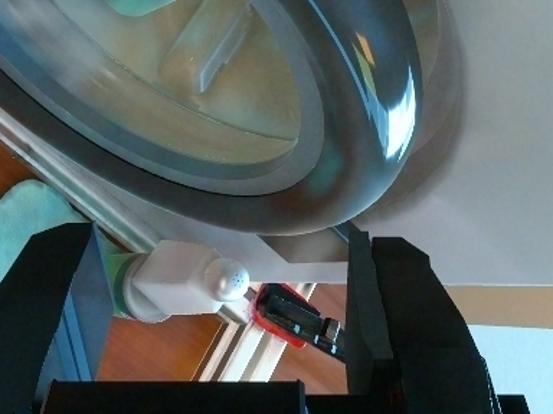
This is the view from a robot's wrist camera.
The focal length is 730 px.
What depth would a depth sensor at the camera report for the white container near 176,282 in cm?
The distance between the camera and the white container near 176,282 comes out to 42.4 cm.
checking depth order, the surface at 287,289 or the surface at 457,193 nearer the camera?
Of the surface at 287,289 and the surface at 457,193, the camera is closer to the surface at 457,193.
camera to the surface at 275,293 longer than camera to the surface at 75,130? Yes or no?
Yes
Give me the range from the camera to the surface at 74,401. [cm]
From the viewpoint of this photo, the surface at 74,401 is 7.5 cm away.
